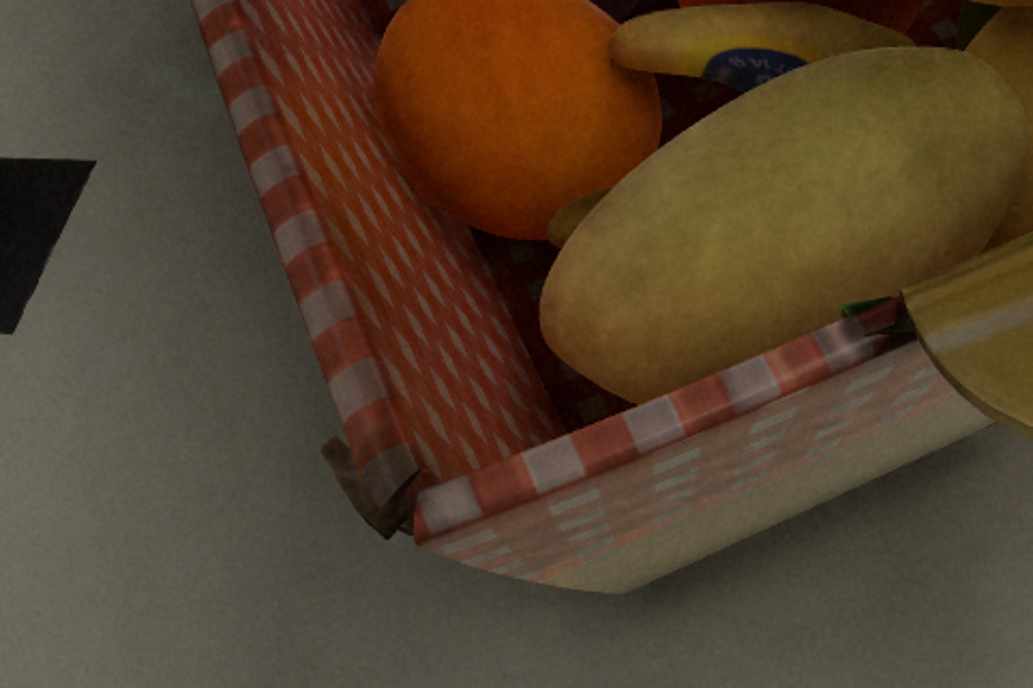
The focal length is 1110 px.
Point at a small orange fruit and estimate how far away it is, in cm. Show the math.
Pixel: (496, 131)
Opposite edges: (409, 173), (606, 15)
Apparent size = √((606 - 409)² + (173 - 15)²) = 253 px
Physical size ≈ 4.5 cm
Distance from the camera = focal length · physical size / apparent size = 1110 · 4.5 / 253 = 19.7 cm
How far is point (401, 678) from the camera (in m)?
0.195
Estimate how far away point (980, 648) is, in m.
0.184
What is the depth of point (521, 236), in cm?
21.0
